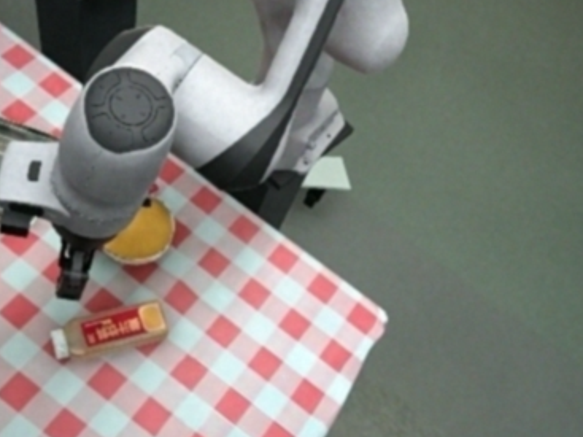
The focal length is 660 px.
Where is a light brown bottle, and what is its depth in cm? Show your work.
Location: (138, 317)
Edge pixels: (66, 342), (165, 319)
Apparent size = √((165 − 66)² + (342 − 319)²) = 102 px
Actual size ≈ 13.5 cm
Distance from the camera = focal length × actual size ÷ apparent size = 660 × 13.5 ÷ 102 = 87.4 cm
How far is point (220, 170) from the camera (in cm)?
60.6
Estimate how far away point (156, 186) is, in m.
1.072
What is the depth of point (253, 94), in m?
0.605
